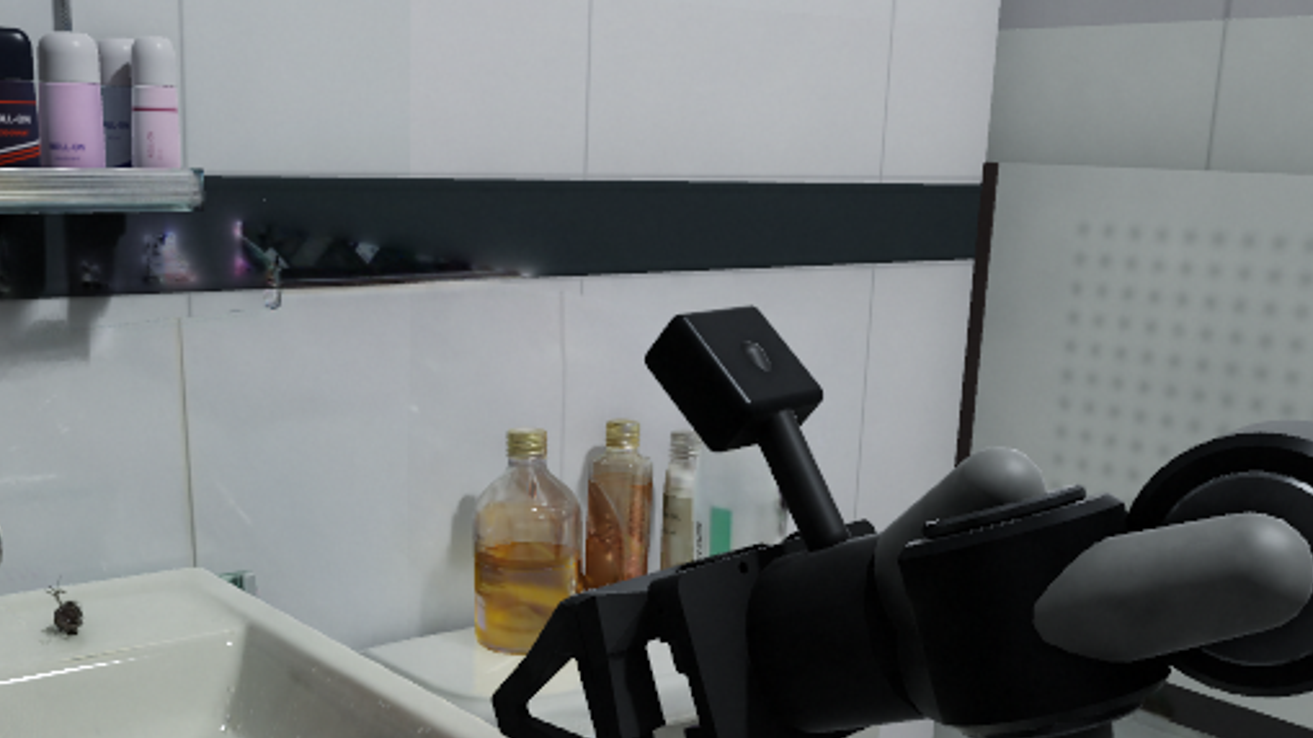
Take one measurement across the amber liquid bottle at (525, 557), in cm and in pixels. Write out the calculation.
Real span: about 7.5 cm
Opposite edges: (474, 557), (582, 557)
Span in pixels = 582 - 474 = 108 px
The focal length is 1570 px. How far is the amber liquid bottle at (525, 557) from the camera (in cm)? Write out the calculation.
Depth = focal length * real span / span in pixels = 1570 * 7.5 / 108 = 109.0 cm
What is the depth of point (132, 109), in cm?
88.1
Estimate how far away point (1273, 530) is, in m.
0.36
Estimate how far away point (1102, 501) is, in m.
0.39
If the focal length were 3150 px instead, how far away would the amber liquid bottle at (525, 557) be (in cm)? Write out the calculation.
Depth = focal length * real span / span in pixels = 3150 * 7.5 / 108 = 218.8 cm
